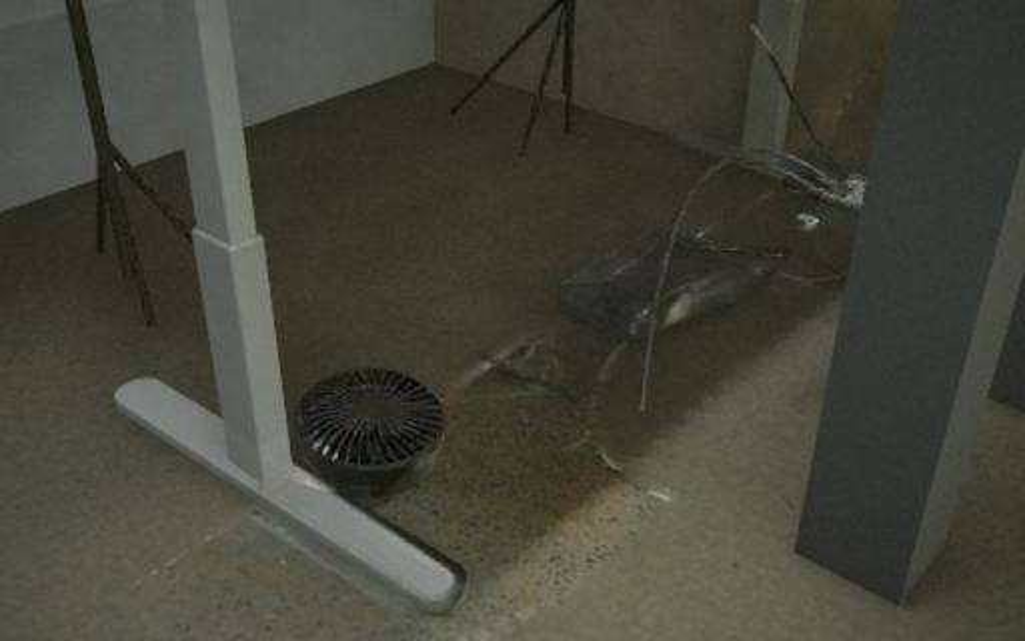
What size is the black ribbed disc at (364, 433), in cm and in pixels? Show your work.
True size ≈ 20.0 cm
Opposite edges: (294, 433), (443, 433)
Size in pixels = 443 − 294 = 149 px
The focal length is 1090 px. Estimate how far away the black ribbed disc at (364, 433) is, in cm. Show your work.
Distance from the camera = focal length × true size / size in pixels = 1090 × 20.0 / 149 = 146.3 cm
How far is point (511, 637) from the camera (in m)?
1.264
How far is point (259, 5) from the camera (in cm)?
250.8
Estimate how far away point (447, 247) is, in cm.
208.8
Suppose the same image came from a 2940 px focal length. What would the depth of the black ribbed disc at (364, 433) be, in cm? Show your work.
Distance from the camera = focal length × true size / size in pixels = 2940 × 20.0 / 149 = 394.6 cm
